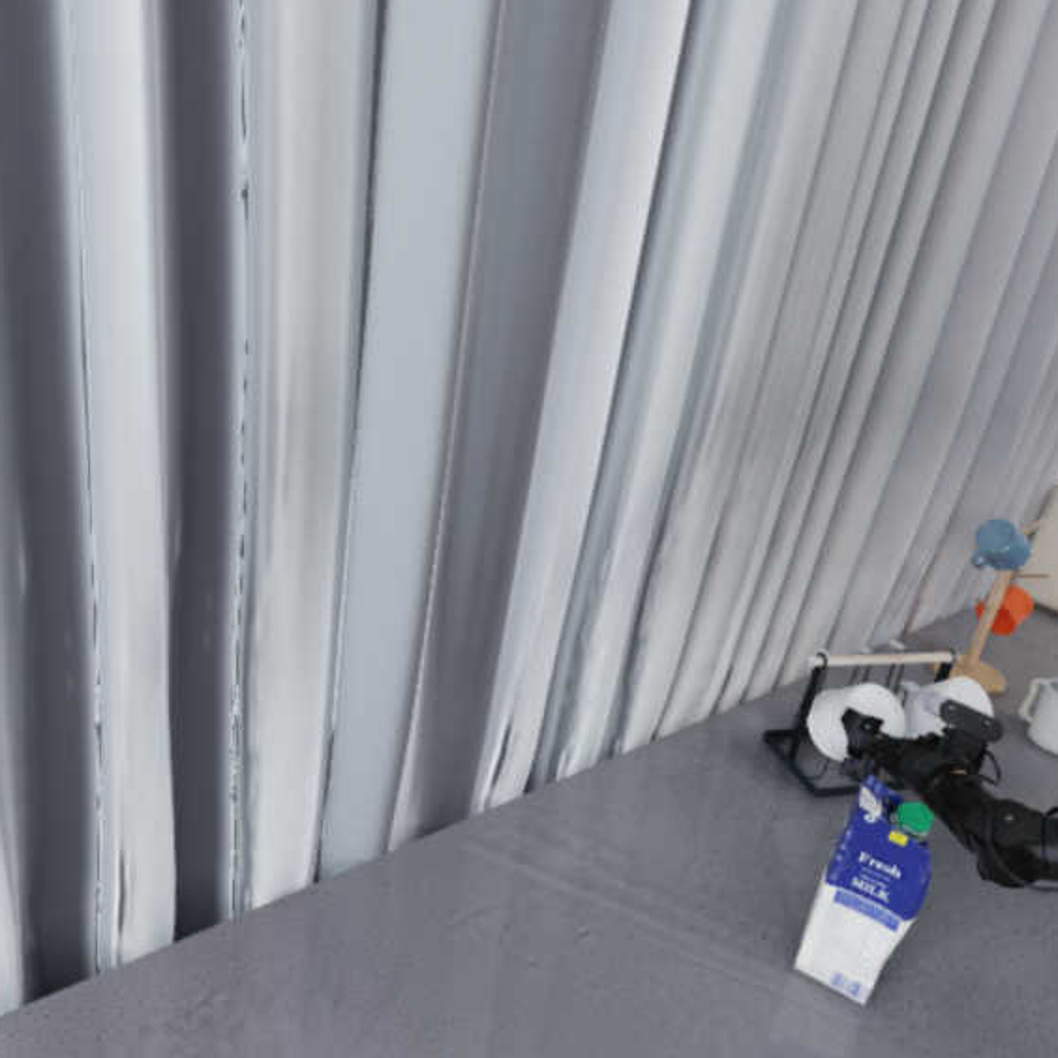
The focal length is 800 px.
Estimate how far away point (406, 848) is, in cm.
85.4
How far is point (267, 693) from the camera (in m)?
0.676
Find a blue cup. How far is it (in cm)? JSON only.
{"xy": [1002, 550], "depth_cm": 130.5}
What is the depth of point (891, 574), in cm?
138.9
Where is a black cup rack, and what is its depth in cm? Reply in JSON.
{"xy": [824, 792], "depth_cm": 104.9}
